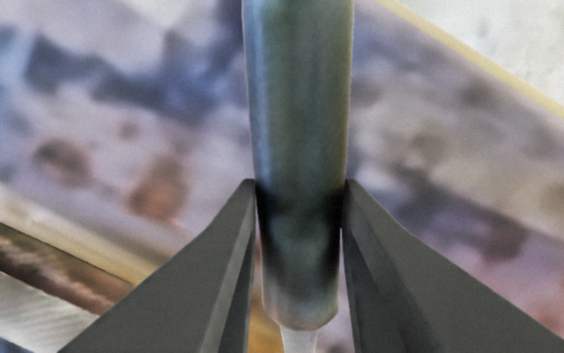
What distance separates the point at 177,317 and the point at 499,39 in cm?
96.3

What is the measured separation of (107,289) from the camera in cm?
16.1

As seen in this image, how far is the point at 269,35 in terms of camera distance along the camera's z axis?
0.333ft

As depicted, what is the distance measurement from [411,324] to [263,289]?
69mm

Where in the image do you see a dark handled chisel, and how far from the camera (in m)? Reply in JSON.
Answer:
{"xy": [293, 234], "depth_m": 0.116}

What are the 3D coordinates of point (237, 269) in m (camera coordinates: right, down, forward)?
(-0.009, 0.019, 0.088)

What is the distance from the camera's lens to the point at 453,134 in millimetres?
148

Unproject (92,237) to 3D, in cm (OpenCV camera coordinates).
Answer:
(-6.9, 2.2, 15.7)

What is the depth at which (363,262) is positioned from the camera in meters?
0.113

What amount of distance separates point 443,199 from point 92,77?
127 mm

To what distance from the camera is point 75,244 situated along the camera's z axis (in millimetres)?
158

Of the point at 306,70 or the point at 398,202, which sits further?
the point at 398,202

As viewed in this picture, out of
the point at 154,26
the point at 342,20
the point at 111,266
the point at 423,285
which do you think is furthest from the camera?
the point at 111,266

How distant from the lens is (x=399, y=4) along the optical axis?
0.139 metres

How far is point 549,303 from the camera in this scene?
165mm

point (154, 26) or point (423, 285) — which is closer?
point (423, 285)

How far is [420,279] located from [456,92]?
0.305ft

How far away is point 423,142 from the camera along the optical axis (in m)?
0.149
